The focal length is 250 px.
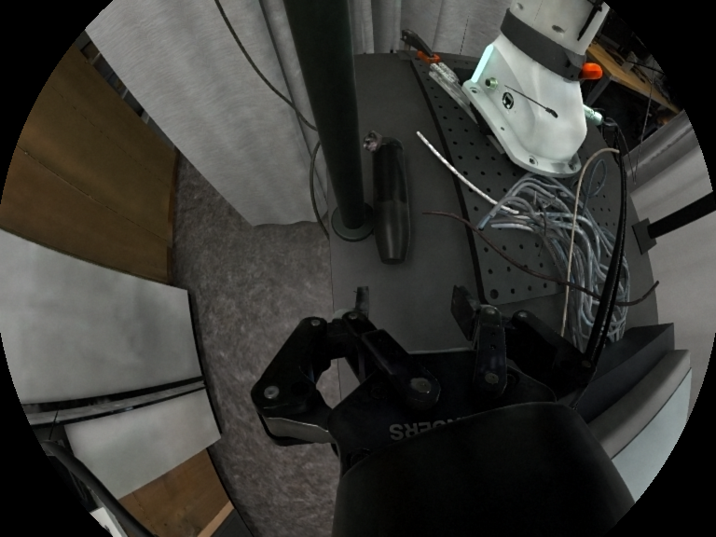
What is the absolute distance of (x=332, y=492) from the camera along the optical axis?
3.289 ft

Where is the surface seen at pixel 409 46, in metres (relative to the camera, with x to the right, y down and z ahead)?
(0.104, -0.447, 0.356)

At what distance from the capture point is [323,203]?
120.5 centimetres

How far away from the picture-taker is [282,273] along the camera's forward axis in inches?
50.14

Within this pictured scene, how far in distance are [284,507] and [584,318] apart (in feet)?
5.694

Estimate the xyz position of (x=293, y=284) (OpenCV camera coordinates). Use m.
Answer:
(-0.334, 0.084, 1.259)

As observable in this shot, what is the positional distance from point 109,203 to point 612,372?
1.646m

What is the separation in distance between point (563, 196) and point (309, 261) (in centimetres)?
116.7

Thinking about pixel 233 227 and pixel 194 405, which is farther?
pixel 233 227

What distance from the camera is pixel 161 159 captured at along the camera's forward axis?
1.215 m

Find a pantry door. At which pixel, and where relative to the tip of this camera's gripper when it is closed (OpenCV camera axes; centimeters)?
[146, 194], offset (-128.3, -45.7, 89.1)

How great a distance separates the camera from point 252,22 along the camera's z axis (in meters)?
0.320

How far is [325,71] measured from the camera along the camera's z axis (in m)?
0.090

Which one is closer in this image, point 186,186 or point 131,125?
point 131,125

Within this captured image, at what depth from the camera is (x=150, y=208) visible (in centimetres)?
109.4

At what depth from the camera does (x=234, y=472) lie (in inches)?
40.61

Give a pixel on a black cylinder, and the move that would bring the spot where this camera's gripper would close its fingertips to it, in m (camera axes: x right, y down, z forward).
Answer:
(394, 189), offset (0.002, -0.102, 0.079)

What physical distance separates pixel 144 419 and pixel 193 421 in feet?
1.038
